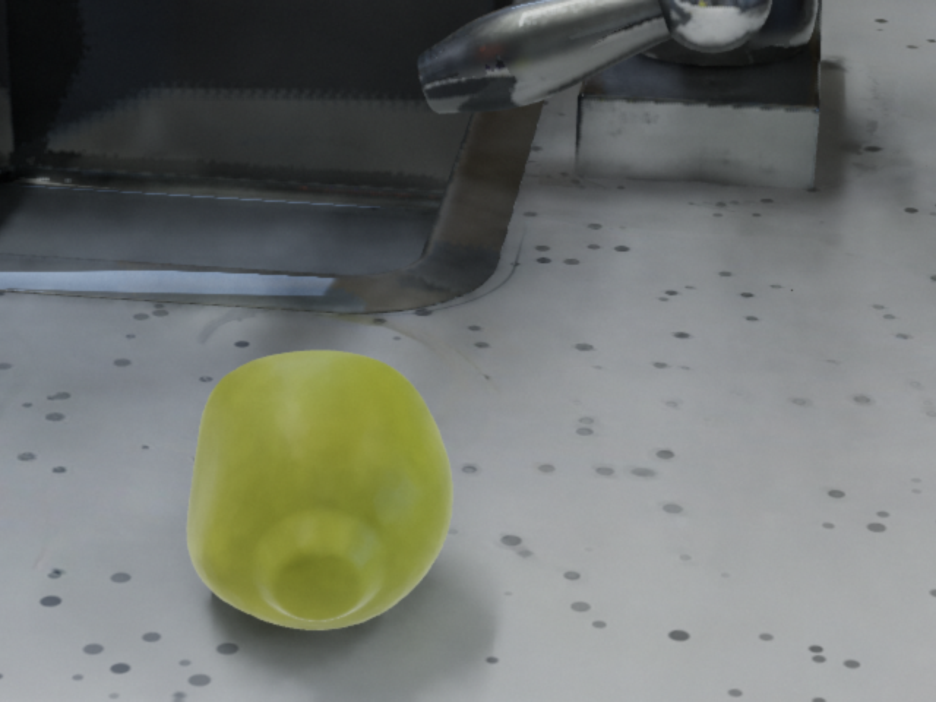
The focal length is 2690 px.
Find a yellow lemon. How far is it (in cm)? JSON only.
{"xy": [360, 509], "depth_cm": 37.9}
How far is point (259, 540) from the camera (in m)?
0.380
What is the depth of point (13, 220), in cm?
73.3
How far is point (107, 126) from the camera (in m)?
0.751
